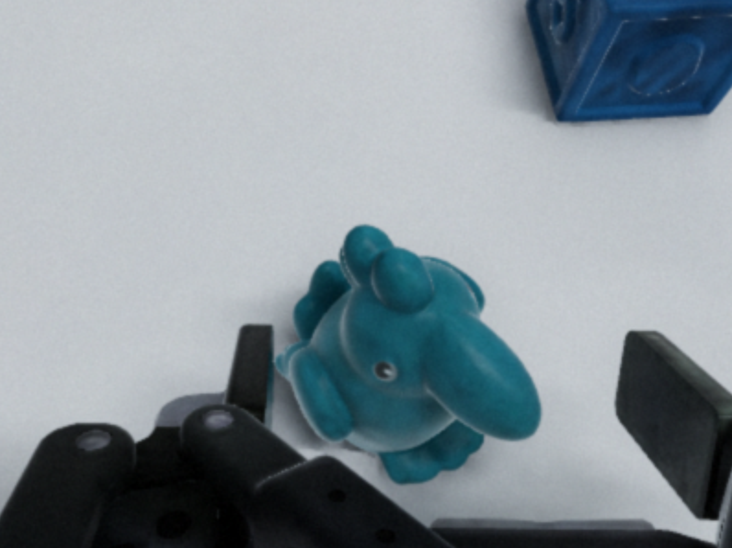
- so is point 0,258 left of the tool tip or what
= Yes.
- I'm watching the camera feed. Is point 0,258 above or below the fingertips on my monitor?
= Above.
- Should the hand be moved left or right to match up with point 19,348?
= left
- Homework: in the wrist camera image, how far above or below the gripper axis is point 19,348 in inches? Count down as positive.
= 0.8
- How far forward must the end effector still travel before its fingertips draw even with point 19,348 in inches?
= 1.6
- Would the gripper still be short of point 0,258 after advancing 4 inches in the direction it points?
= No.
